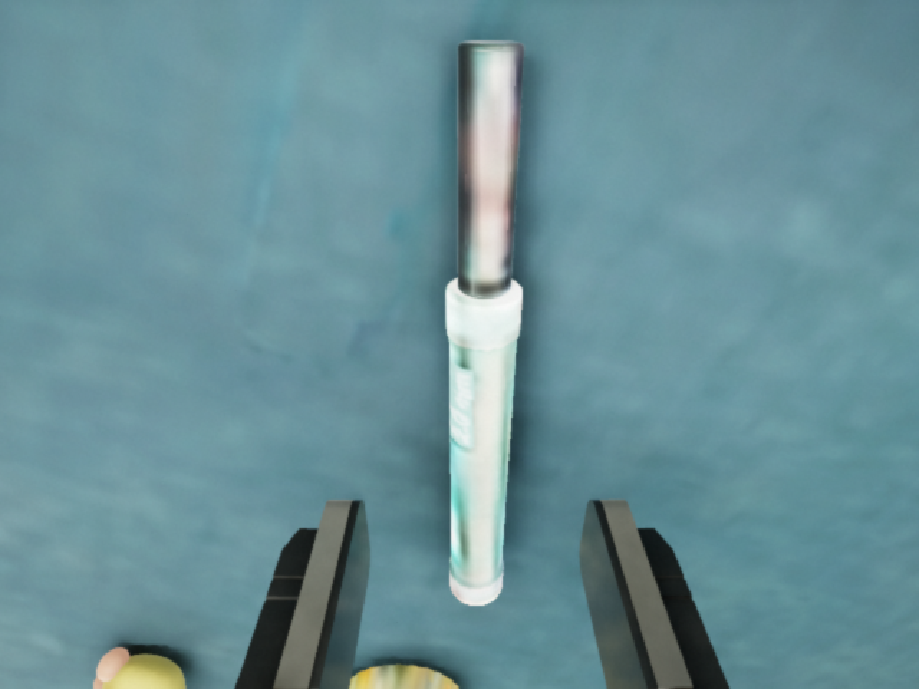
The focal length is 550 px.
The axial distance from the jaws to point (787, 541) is 0.038 m.
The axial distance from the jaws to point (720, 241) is 0.038 m.
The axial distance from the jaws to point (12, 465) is 0.041 m.
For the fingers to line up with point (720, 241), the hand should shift 0.052 m right.
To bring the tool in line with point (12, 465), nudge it left.
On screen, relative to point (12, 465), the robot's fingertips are lower.
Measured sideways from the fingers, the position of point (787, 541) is 0.097 m right.
